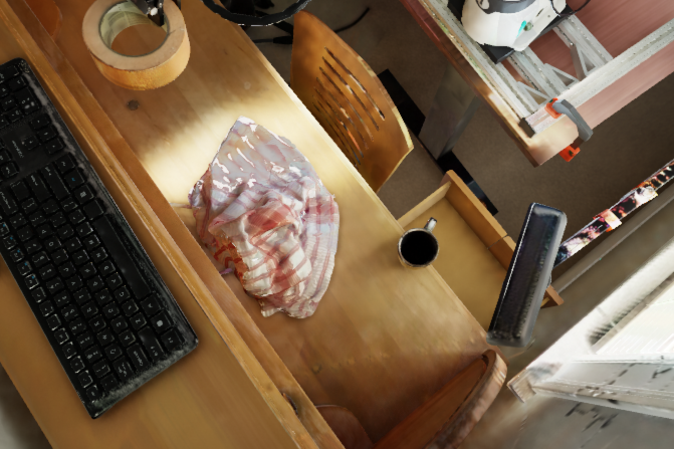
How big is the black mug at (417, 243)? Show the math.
Actual span ≈ 7.5 cm
Endpoints: (416, 228), (420, 269)
Span in the image = sqrt((420 - 416)^2 + (269 - 228)^2) = 41 px
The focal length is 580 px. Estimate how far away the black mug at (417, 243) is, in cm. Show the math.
Depth = focal length * actual span / span in the image = 580 * 7.5 / 41 = 106.1 cm
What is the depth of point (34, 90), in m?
0.732
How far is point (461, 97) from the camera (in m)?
1.472
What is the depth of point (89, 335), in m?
0.647
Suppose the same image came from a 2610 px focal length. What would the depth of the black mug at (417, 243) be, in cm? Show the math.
Depth = focal length * actual span / span in the image = 2610 * 7.5 / 41 = 477.4 cm
